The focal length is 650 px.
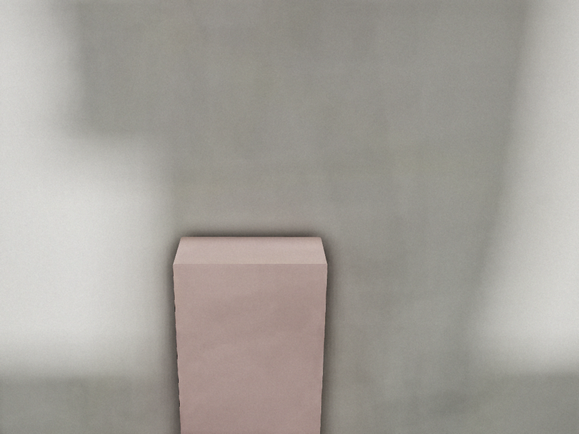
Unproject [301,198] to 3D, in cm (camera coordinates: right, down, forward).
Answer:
(0.2, -0.3, 8.9)

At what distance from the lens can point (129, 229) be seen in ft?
0.295

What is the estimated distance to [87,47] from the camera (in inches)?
3.19

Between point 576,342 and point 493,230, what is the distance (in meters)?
0.024

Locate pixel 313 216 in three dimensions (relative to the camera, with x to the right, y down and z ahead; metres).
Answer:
(0.003, 0.000, 0.090)

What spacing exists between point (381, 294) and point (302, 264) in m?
0.018

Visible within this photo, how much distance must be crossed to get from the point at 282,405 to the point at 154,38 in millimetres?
52

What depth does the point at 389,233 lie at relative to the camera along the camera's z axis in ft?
0.301

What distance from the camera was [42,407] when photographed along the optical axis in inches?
3.92

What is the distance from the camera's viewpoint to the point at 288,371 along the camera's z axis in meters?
0.088

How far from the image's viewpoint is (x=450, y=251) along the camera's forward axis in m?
0.093

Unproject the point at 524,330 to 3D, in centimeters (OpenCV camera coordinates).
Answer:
(3.6, 1.7, 9.8)

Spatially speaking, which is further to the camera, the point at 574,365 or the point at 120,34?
the point at 574,365

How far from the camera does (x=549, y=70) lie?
0.085 m

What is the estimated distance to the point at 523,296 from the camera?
0.096 meters

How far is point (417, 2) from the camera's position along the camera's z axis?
8.1 cm

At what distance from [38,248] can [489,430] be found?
0.075 m

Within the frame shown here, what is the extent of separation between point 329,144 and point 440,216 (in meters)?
0.019
